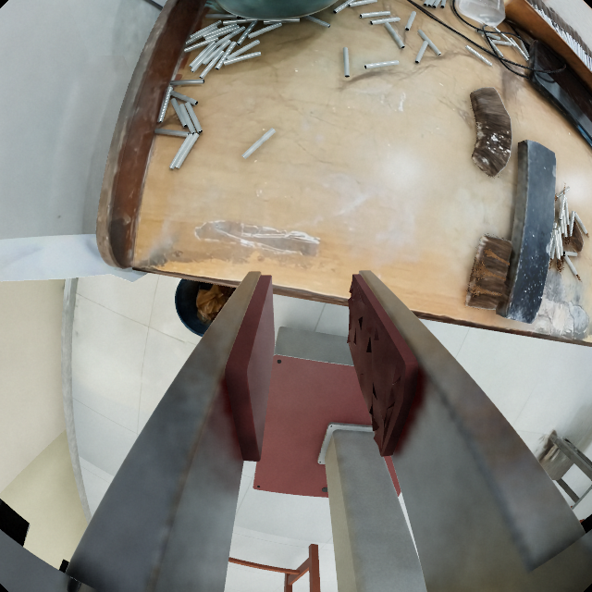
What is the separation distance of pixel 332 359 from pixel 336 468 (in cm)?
31.1

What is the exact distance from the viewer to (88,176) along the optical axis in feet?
0.558

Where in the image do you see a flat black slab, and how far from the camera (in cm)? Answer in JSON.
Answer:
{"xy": [536, 80], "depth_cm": 15.5}

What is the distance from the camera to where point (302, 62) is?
173mm

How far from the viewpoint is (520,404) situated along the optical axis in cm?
115.4

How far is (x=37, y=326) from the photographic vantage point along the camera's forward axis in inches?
33.30

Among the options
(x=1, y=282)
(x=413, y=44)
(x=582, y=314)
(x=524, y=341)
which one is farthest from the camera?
(x=524, y=341)

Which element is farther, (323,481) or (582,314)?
(323,481)

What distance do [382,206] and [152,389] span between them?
50.54 inches

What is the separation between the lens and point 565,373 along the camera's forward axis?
3.682 feet

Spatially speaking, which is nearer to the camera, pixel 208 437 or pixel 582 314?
pixel 208 437

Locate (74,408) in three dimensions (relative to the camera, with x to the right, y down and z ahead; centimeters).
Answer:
(-126.3, 64.1, 118.6)

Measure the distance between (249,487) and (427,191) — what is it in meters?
1.562

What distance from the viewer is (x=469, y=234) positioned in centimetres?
20.0

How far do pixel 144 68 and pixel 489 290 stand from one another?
319mm

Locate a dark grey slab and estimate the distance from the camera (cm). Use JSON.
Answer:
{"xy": [535, 201], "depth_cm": 17.4}

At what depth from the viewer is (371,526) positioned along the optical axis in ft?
1.461

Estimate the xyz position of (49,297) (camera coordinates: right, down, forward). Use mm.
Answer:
(-1051, 6, 892)

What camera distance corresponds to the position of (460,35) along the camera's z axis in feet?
0.519
